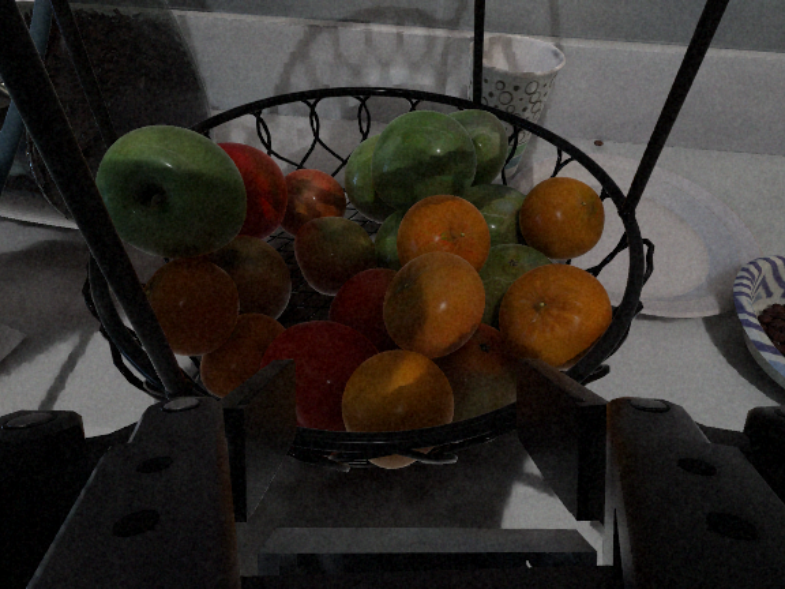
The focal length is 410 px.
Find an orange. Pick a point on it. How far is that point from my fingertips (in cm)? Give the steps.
Where the fingertips would meet: at (406, 392), depth: about 11.4 cm
Orange: at (440, 311), depth: about 17.9 cm
Ahead = object depth - fingertip depth = 17.9 - 11.4 = 6.5 cm
Right of the fingertips: about 1.7 cm
Down from the fingertips: about -2.0 cm
Total distance = sqrt(ahead^2 + right^2 + down^2) = sqrt(6.5^2 + 1.7^2 + (-2.0)^2) = 7.0 cm
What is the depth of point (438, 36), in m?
0.433
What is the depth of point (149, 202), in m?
0.202
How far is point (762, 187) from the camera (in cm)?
44.9
